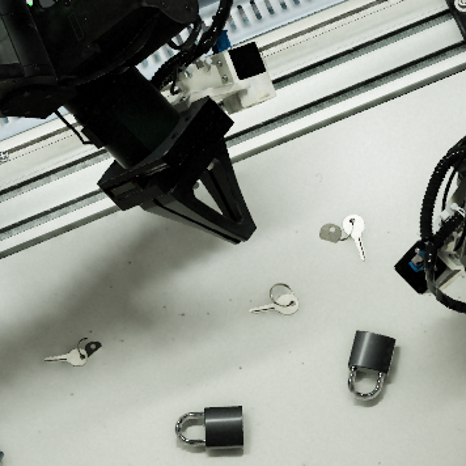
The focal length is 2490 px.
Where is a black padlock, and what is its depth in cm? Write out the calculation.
Pixel: (368, 358)
Opposite edges: (360, 399), (376, 333)
Span in pixels = sqrt((376 - 360)^2 + (399 - 333)^2) = 68 px
Real span: about 5.2 cm
Distance from the camera = focal length * real span / span in pixels = 2490 * 5.2 / 68 = 190.4 cm
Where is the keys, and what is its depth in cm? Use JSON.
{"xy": [355, 234], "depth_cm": 193.9}
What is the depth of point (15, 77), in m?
1.678
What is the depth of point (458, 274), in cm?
184.4
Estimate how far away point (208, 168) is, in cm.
179.7
